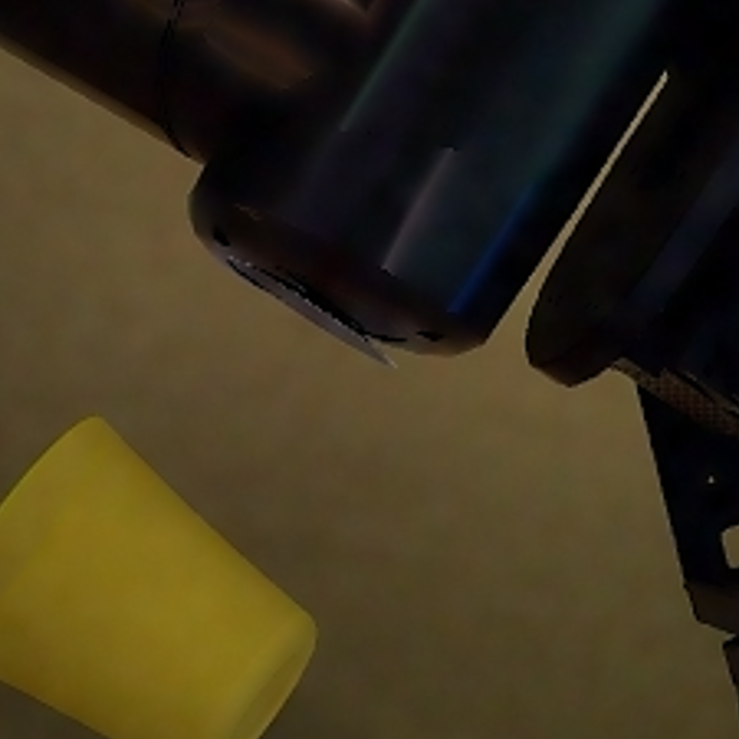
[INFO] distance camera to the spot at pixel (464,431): 1.9 metres.
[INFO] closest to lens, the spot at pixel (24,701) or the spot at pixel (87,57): The spot at pixel (87,57).
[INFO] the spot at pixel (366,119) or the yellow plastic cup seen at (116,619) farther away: The yellow plastic cup seen at (116,619).
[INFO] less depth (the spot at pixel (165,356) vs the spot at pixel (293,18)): The spot at pixel (293,18).
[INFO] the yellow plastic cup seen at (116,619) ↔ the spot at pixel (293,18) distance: 0.3 metres.
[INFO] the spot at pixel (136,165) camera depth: 1.9 metres.
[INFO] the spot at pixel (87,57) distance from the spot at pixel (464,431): 0.3 metres.
